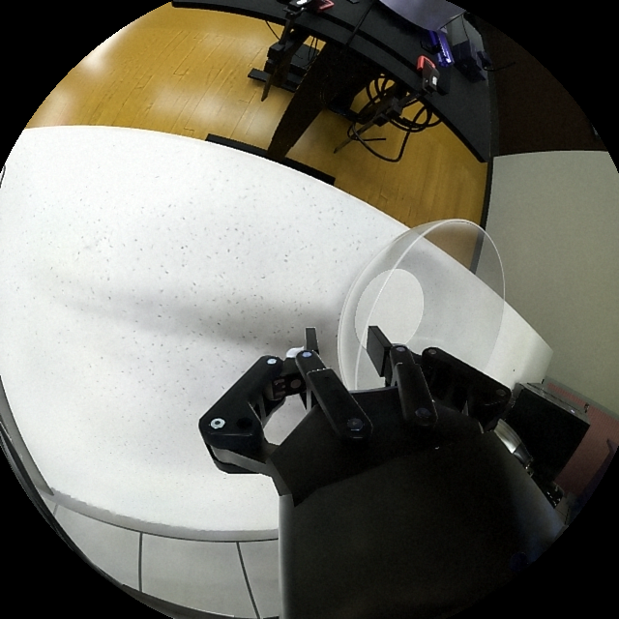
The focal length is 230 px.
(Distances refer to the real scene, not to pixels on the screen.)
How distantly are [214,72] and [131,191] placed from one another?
125.1 centimetres

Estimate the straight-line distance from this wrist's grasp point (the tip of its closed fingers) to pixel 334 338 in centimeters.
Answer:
6.1

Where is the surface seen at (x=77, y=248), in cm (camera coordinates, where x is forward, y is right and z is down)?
(12.5, -20.0, -5.3)

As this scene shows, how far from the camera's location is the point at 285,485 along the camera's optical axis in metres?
0.053

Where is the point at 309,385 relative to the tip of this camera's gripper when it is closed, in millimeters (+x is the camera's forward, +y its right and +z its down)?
(-73, -23, 11)

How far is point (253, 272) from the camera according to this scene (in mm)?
188

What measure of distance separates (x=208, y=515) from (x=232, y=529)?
0.083m

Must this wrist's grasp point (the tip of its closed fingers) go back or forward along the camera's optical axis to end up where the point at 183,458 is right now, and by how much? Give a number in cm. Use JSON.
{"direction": "forward", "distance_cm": 4.0}

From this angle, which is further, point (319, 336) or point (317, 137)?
point (317, 137)

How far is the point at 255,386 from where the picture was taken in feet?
0.309

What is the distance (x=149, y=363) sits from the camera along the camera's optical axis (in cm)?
17.4

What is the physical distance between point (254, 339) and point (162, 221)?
0.426ft

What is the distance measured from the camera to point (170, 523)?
0.763 ft

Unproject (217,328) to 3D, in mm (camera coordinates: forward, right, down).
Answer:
(189, -79, 16)

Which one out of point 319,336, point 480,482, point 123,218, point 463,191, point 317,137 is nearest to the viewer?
point 480,482

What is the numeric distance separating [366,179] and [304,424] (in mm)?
1278

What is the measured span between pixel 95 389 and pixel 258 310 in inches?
7.76

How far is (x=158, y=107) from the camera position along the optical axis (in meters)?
0.632

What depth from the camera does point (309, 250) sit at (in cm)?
19.9

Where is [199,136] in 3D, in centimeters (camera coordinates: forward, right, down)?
(76.3, -49.4, -77.6)

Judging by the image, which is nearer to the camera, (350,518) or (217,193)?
(350,518)

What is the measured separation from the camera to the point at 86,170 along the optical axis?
108 millimetres

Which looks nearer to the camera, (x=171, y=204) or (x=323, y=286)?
(x=171, y=204)

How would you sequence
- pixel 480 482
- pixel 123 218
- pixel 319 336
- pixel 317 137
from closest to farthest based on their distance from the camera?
pixel 480 482 → pixel 123 218 → pixel 319 336 → pixel 317 137

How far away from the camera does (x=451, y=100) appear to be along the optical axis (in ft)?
0.743

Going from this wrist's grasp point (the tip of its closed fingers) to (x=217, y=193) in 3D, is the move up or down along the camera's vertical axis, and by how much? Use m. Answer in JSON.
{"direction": "up", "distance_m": 0.113}

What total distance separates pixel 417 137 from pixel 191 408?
171.8 cm
